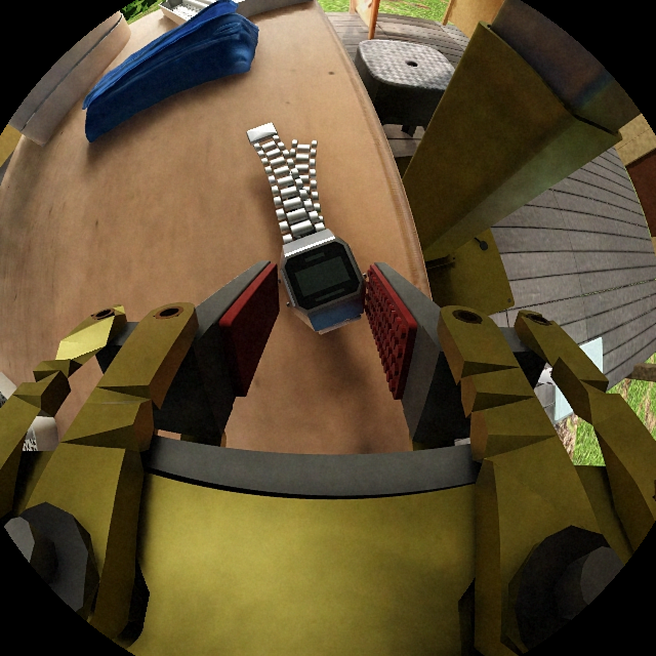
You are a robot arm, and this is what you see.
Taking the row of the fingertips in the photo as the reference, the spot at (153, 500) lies below it.
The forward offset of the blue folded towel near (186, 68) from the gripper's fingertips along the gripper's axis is 96 mm.
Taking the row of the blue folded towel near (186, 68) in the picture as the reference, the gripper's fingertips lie below it.
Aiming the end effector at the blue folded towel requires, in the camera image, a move up.
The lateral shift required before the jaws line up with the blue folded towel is 114 mm to the left.
